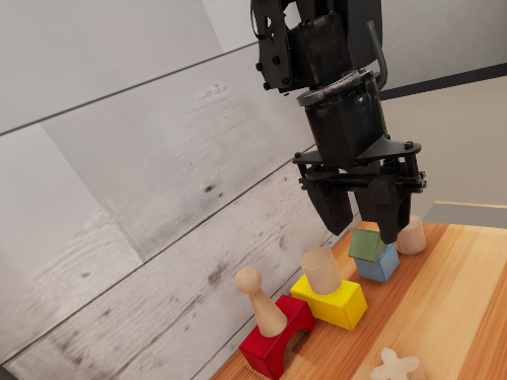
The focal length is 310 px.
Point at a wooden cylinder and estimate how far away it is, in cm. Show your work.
Position in the image: (324, 264)
Opposite edges: (312, 249), (331, 292)
Size in pixels = √((331 − 312)² + (292 − 249)²) = 47 px
Physical size ≈ 4.0 cm
Distance from the camera = focal length × physical size / size in pixels = 310 × 4.0 / 47 = 26.4 cm
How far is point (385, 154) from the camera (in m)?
0.184
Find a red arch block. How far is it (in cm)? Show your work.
Position in the image: (267, 362)
Opposite edges: (254, 369), (302, 300)
Size in pixels = √((302 − 254)² + (369 − 300)²) = 84 px
Physical size ≈ 6.7 cm
Distance from the camera = focal length × physical size / size in pixels = 310 × 6.7 / 84 = 24.7 cm
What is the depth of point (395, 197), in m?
0.192
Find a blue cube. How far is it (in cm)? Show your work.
Position in the image: (381, 275)
Opposite edges: (359, 275), (398, 258)
Size in pixels = √((398 − 359)² + (275 − 258)²) = 43 px
Physical size ≈ 4.1 cm
Distance from the camera = focal length × physical size / size in pixels = 310 × 4.1 / 43 = 29.6 cm
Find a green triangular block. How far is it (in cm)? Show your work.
Position in the image: (371, 244)
Opposite edges: (350, 241), (385, 248)
Size in pixels = √((385 − 350)² + (248 − 241)²) = 36 px
Physical size ≈ 3.2 cm
Distance from the camera = focal length × physical size / size in pixels = 310 × 3.2 / 36 = 27.6 cm
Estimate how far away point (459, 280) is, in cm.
26.2
